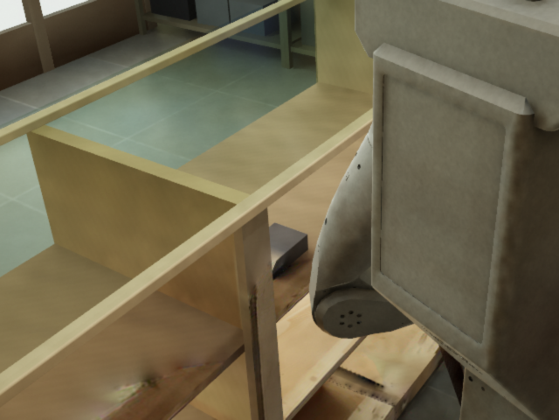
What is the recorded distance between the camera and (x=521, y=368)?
74.7 cm

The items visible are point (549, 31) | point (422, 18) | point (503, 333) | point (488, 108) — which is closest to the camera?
point (549, 31)

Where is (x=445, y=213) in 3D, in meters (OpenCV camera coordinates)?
(0.152, 0.004, 0.705)

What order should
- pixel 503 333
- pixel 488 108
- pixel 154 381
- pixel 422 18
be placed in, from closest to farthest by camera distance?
pixel 488 108, pixel 422 18, pixel 503 333, pixel 154 381

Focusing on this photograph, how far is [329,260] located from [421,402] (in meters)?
0.886

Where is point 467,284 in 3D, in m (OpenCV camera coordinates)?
(0.175, 0.069, 0.712)

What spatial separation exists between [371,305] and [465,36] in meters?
0.625

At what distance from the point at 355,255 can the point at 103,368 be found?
0.420 metres

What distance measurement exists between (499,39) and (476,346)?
11.62 inches

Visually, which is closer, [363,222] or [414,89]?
[414,89]

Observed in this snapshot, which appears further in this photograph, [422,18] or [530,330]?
[530,330]

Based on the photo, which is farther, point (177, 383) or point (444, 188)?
point (177, 383)

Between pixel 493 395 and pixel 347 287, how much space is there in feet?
0.889

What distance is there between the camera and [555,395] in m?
0.818

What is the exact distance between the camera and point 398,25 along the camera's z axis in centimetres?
68.1

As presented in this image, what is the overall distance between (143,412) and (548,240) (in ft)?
2.118

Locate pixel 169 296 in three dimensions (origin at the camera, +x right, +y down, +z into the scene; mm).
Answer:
(-187, 146, 1305)

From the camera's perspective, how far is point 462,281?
71.6 centimetres

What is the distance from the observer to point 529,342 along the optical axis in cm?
73.5

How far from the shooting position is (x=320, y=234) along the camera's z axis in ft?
3.737

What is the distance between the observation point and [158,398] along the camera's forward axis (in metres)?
1.104

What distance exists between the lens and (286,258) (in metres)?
1.342

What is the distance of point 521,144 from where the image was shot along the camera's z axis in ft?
1.960
